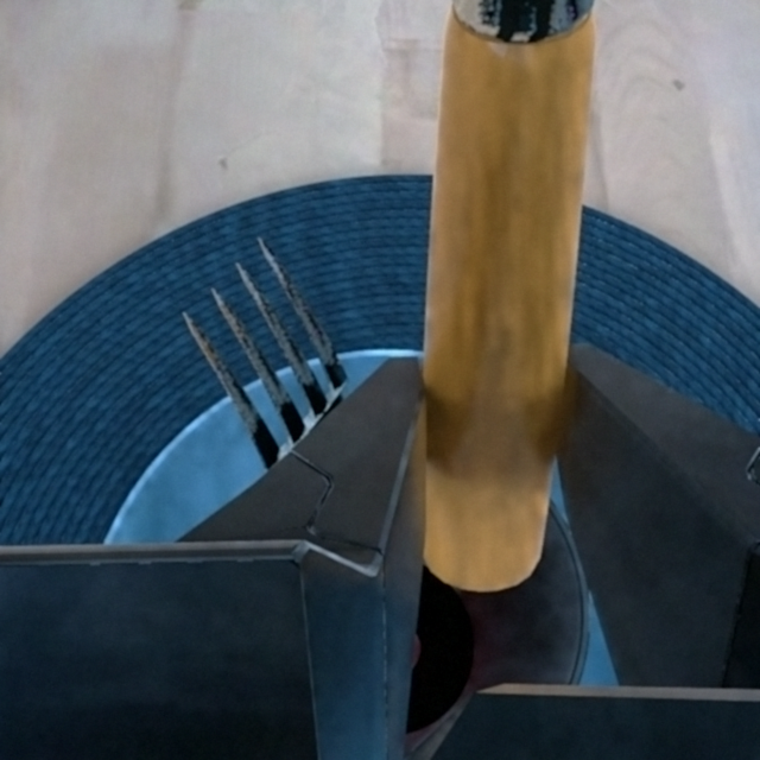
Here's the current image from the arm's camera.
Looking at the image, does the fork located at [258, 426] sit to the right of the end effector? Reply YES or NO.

NO.

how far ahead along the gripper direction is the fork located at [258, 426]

Around 1.6 inches to go.

